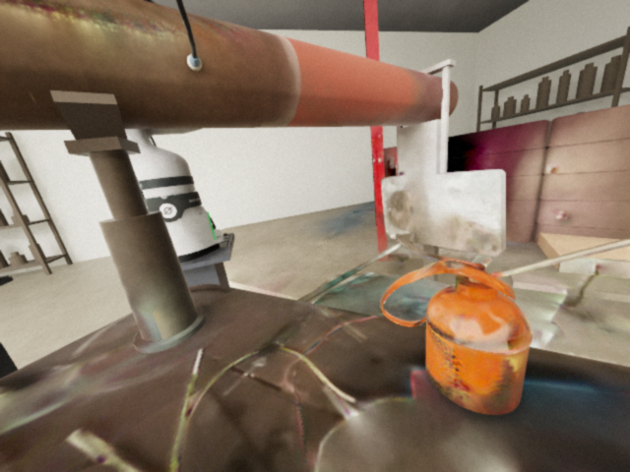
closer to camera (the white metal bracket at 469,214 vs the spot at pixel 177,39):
the spot at pixel 177,39
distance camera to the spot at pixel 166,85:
0.250 metres
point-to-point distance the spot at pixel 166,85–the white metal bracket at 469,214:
0.718 metres
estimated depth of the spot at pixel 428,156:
0.674 metres
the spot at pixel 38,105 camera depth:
0.209 metres
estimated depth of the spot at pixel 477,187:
0.600 metres
